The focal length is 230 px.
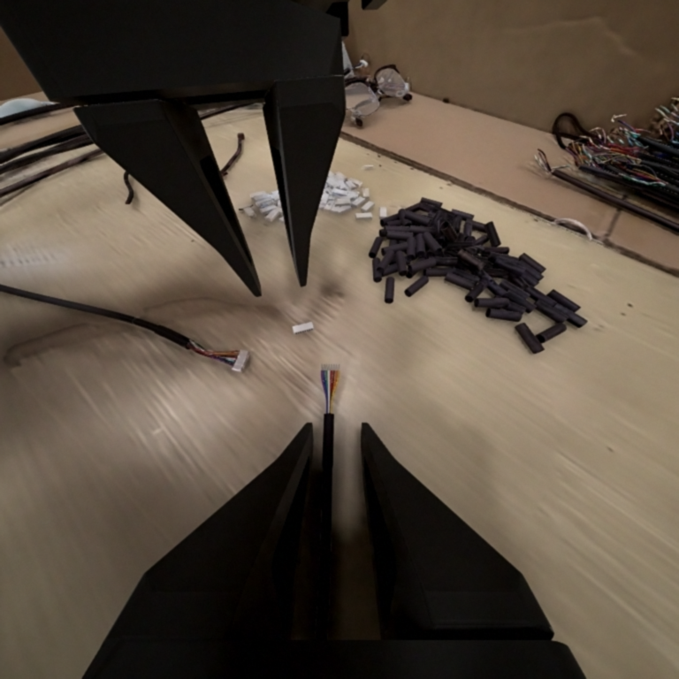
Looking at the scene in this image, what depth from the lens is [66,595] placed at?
9.4 cm

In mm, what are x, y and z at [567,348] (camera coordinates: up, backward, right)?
(-6, -152, 149)

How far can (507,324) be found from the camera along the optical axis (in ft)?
0.526

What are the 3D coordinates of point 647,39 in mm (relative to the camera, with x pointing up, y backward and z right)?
(280, -217, 288)

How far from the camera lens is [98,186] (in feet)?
0.776

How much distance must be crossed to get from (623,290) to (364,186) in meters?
0.236

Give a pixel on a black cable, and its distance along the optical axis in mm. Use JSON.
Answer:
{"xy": [240, 364], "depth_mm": 140}

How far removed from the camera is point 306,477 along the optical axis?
9.8 centimetres

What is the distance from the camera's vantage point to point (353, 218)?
21.6 cm

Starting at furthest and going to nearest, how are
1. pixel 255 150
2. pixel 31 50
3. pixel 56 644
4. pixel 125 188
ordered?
pixel 255 150
pixel 125 188
pixel 56 644
pixel 31 50

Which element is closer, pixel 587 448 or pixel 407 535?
pixel 407 535

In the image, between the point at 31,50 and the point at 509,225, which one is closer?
the point at 31,50

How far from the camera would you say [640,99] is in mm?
239

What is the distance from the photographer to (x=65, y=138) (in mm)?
272

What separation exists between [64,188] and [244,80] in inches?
12.61

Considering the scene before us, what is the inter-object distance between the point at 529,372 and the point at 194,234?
0.274m

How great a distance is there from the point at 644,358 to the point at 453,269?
0.130 metres

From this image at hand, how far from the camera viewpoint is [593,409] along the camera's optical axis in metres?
0.133
